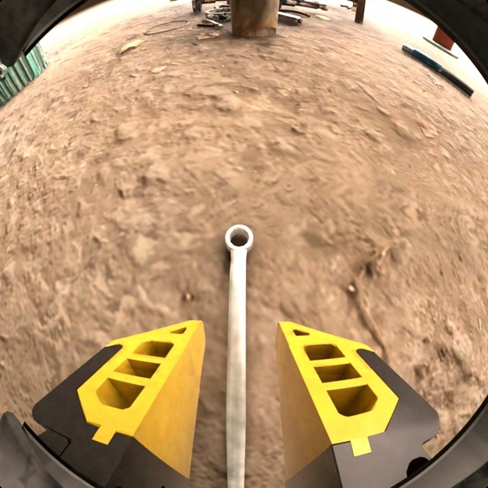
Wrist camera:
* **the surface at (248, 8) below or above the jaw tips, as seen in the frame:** Above.
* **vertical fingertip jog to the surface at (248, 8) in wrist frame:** 30.5cm up.
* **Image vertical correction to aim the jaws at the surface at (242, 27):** Up.
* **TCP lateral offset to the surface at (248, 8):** 0.4cm to the right.
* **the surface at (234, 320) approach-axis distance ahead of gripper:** 1.3cm.
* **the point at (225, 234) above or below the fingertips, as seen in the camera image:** Above.
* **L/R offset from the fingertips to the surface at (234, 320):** 0.3cm to the left.
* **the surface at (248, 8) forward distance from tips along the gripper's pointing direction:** 31.9cm.
